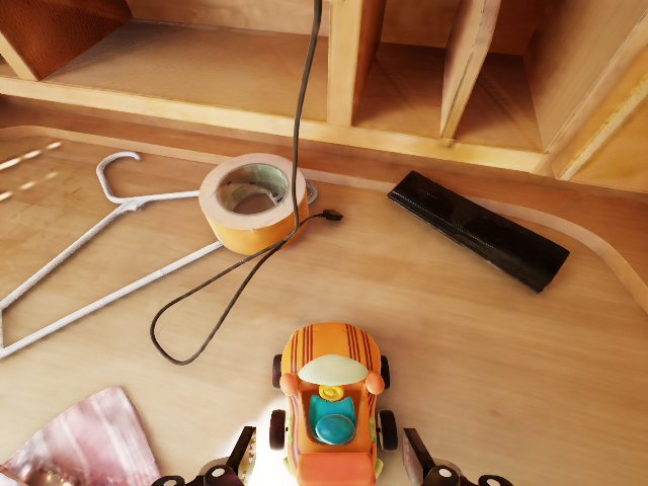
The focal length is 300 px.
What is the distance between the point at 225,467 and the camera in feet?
0.45

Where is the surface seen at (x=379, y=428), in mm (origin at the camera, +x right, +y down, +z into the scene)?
(43, 145, 237)

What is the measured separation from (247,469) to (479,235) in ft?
0.96

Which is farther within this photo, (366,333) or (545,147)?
(366,333)

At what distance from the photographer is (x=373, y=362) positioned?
22.8cm

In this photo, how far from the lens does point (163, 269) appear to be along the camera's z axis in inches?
12.94

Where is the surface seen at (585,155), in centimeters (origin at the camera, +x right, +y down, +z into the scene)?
(15.3, -5.1, 17.8)

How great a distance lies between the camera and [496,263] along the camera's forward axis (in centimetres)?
32.5

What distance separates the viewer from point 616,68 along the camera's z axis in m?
0.15

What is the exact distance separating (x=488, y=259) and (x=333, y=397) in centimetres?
22.2

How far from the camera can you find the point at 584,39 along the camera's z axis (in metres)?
0.18

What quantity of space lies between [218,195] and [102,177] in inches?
8.06

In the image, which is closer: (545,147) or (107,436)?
(545,147)

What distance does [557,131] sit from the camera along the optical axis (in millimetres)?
190

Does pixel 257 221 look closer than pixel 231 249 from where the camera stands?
Yes

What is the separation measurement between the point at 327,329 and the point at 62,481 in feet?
0.75

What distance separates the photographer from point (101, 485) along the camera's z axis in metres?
0.23

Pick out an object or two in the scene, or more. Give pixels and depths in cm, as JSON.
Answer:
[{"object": "orange toy car", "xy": [340, 444], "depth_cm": 20.1}, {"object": "white clothes hanger", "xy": [137, 203], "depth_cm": 38.7}, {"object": "black keyboard cable", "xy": [315, 27], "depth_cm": 12.8}]
